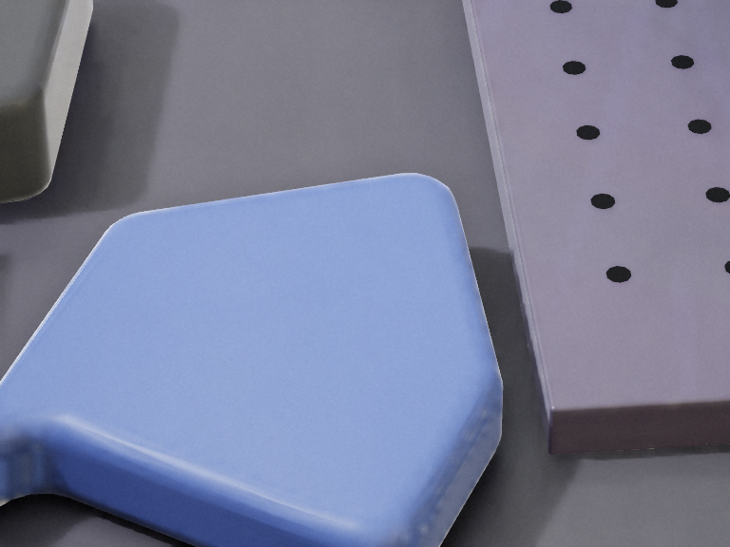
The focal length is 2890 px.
### Checking: how far is the spot at 564,536 from my camera right now, in mm?
approximately 562 mm

### What distance separates the spot at 176,79 from the camera, in mm?
approximately 680 mm

### Work out how far the spot at 384,434 is from the camera's viewpoint. (Unit: mm)
approximately 552 mm

### What's the depth of the spot at 487,219 in this frame, in mm?
approximately 639 mm

### Let me know the depth of the spot at 620,235. (Unit: mm)
approximately 613 mm

### How far do you reckon the spot at 9,153 is from the spot at 176,79, in mm?
approximately 61 mm

